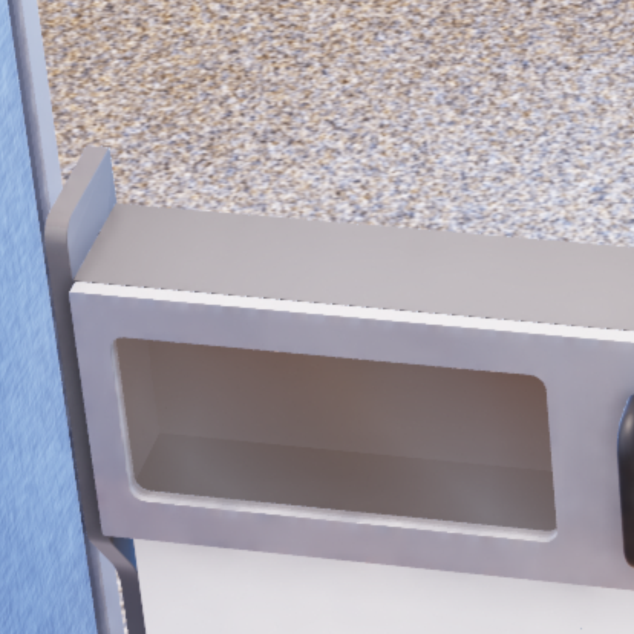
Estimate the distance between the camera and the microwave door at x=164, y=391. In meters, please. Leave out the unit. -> 2.53
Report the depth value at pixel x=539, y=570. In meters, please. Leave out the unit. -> 2.52
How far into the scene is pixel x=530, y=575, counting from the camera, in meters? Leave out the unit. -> 2.53
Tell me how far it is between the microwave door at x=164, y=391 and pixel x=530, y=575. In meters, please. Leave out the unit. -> 0.20
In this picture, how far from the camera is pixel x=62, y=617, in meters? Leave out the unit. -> 2.83
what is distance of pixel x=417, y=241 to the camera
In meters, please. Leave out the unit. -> 2.51
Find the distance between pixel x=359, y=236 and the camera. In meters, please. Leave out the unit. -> 2.52
